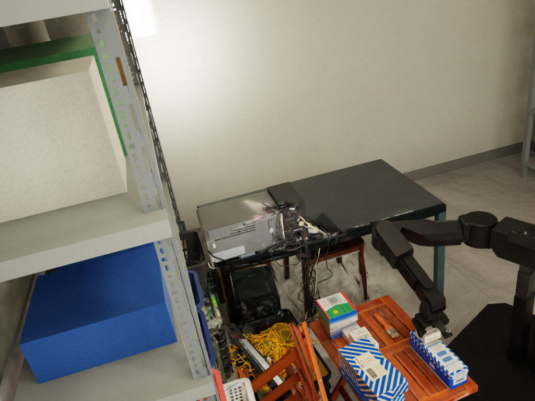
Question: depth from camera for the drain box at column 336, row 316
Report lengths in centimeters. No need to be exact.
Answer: approximately 199 centimetres

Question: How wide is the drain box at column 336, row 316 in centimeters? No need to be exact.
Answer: approximately 15 centimetres

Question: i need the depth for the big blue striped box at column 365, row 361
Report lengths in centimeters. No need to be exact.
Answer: approximately 173 centimetres

